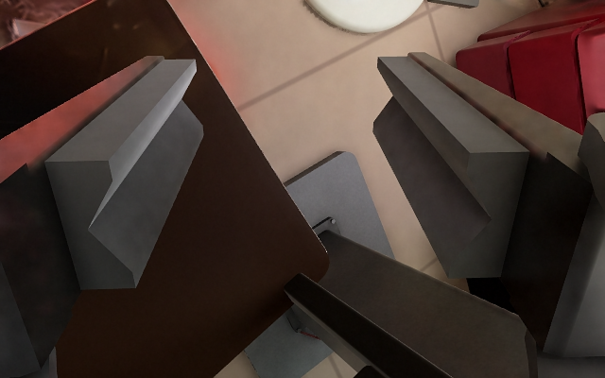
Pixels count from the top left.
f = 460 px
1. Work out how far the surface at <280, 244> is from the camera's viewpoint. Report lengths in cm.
53.1 cm
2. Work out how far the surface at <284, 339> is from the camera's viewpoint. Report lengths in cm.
101.7 cm
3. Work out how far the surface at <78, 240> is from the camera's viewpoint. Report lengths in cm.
5.9 cm
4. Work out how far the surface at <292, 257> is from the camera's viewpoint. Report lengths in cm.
54.1 cm
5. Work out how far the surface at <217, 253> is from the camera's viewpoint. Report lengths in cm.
49.8 cm
